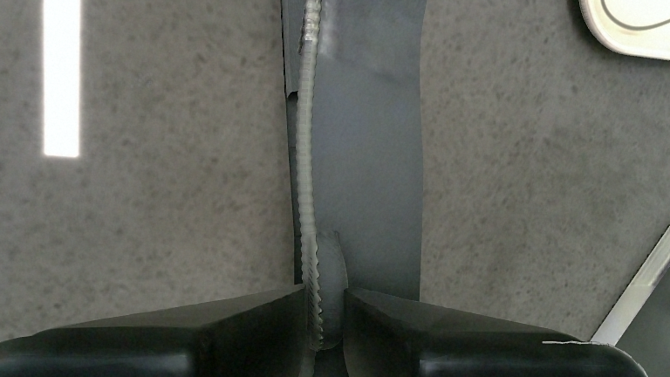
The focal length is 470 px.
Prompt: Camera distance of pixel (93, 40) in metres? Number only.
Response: 0.196

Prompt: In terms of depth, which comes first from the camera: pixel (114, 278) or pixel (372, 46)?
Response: pixel (372, 46)

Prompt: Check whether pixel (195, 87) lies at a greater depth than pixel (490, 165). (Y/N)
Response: N

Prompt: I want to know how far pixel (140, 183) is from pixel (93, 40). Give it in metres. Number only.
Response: 0.063

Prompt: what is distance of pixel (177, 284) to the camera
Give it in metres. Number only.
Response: 0.229

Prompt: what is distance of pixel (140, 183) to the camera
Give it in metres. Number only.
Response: 0.214

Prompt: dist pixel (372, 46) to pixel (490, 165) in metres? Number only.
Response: 0.156

